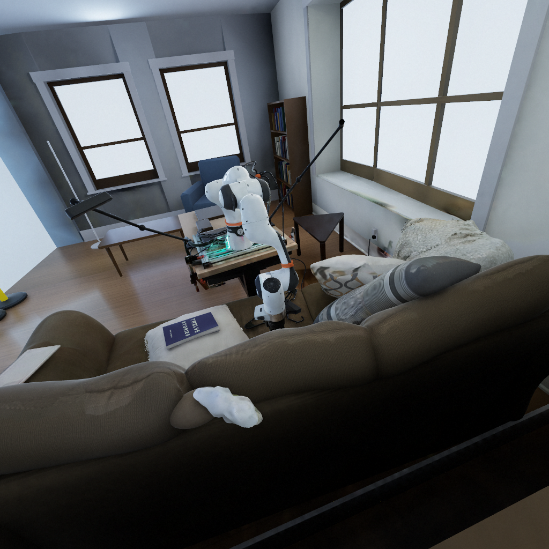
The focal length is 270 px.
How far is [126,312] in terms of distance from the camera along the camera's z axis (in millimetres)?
2516

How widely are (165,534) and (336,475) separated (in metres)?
0.63

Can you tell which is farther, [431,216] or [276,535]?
[431,216]

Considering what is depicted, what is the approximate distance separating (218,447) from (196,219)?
183.2 centimetres

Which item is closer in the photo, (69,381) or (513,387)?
(69,381)

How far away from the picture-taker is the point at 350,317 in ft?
3.75

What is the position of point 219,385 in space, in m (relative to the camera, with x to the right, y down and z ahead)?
(-0.145, 0.292, 0.714)

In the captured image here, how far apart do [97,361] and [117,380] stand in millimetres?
659

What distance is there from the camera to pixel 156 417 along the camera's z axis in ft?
2.14

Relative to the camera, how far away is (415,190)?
7.628 ft

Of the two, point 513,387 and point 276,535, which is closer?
point 276,535

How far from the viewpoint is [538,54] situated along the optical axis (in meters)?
1.11

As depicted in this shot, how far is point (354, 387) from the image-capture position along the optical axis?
77.7cm

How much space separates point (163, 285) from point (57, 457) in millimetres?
2338

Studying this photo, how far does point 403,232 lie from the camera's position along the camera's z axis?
149.3 cm

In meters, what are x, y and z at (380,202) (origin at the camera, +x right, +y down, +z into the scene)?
(0.944, -0.635, 2.399)

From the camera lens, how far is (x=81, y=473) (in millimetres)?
669
